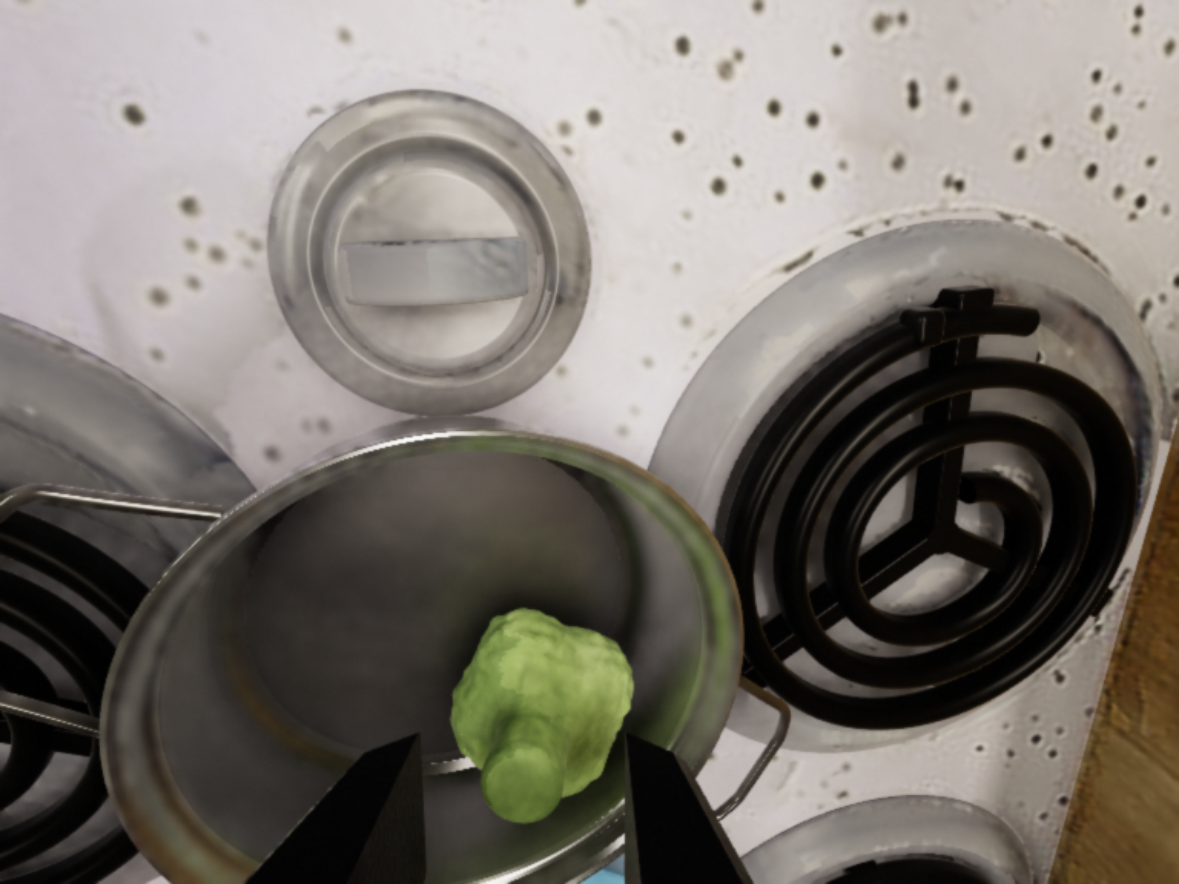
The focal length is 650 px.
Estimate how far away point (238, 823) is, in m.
0.111
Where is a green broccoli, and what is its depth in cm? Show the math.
Position in the image: (579, 691)
Opposite edges: (492, 811), (574, 626)
Span in the image = sqrt((574 - 492)**2 + (811 - 626)**2) = 202 px
Real span ~ 3.6 cm
Distance = focal length * real span / span in the image = 650 * 3.6 / 202 = 11.6 cm
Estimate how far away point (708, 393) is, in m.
0.131
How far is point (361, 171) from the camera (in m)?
0.105
